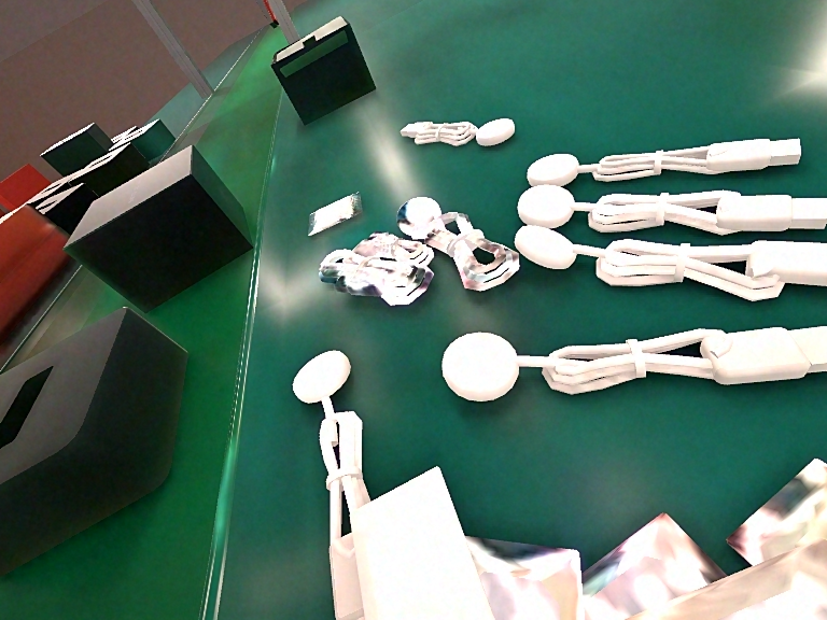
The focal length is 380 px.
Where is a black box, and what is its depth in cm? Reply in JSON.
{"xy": [142, 231], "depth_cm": 29.8}
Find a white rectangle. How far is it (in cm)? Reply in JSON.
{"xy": [410, 543], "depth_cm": 10.3}
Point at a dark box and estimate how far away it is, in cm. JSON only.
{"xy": [347, 85], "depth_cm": 48.2}
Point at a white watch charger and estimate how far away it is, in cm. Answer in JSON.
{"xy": [761, 273], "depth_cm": 12.7}
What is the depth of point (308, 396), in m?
0.16
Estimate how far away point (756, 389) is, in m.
0.11
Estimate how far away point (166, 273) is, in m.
0.32
